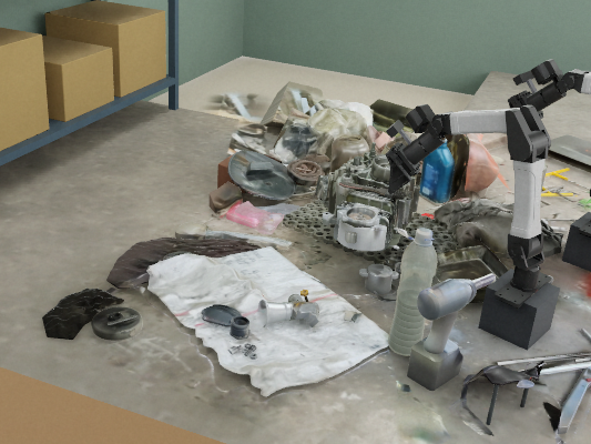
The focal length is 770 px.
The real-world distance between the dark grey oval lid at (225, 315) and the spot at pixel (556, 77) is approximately 1.23 meters.
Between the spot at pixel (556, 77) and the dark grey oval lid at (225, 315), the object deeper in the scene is the spot at pixel (556, 77).
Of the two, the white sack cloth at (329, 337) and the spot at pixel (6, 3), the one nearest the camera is the white sack cloth at (329, 337).
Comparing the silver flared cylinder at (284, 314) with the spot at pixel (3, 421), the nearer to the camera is the spot at pixel (3, 421).
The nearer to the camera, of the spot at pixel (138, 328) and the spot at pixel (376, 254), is the spot at pixel (138, 328).
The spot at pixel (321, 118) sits 2.95 meters from the camera.
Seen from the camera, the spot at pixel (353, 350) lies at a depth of 1.89 meters.
